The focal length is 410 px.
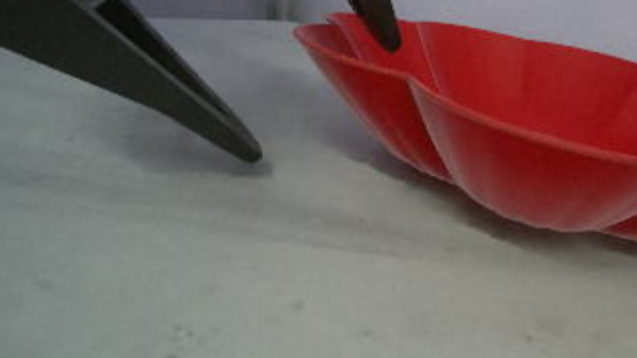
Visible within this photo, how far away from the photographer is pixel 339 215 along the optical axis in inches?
5.97

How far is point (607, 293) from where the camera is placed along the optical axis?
0.364 ft

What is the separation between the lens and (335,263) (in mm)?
126

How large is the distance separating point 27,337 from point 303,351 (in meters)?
0.06

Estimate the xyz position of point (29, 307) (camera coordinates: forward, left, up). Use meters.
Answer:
(0.111, 0.060, -0.031)

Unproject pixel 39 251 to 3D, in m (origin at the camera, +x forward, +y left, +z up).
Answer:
(0.130, 0.067, -0.021)

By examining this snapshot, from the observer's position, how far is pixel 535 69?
0.28 m

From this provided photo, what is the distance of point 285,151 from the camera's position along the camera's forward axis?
20.1 centimetres

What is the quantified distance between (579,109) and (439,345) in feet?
0.79

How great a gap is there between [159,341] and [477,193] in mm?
96

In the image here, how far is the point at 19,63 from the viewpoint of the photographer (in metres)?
0.28

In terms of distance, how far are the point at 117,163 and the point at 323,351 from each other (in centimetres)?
11.8

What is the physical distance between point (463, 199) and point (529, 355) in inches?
3.38

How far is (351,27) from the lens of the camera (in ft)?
0.80

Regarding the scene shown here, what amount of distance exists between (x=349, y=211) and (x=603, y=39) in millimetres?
344

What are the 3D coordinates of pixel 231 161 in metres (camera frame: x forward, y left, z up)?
(0.188, 0.030, 0.005)

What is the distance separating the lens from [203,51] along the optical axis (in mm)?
359

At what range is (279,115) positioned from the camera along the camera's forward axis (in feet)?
0.80
